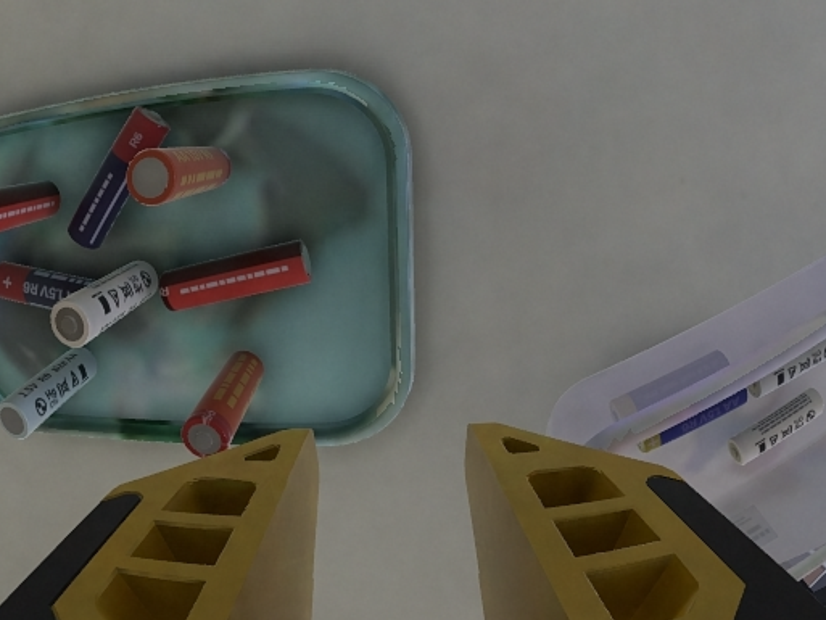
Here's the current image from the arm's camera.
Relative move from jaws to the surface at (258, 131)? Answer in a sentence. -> It needs 0.038 m to the left, 0.036 m up and 0.094 m forward.
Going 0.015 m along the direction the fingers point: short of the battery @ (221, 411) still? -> Yes
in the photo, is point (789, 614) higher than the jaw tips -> No.
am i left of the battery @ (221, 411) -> No
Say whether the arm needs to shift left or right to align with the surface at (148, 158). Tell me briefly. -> Left, no doubt.
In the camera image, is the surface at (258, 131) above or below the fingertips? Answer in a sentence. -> In the camera image, the surface at (258, 131) is above the fingertips.
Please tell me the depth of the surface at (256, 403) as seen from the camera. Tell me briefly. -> Estimated at 0.181 m.
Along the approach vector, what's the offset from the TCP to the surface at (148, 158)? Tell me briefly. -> 0.046 m in the pointing direction.
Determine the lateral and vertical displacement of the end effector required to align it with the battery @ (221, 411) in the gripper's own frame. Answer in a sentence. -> The in-plane displacement from the gripper axis to the battery @ (221, 411) amounts to 0.044 m to the left and 0.024 m down.
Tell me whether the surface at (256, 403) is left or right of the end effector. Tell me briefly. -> The surface at (256, 403)? left.
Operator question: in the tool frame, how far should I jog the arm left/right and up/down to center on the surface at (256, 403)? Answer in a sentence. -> To center the surface at (256, 403) on the tool axis, the gripper moves 0.045 m to the left and 0.053 m down.
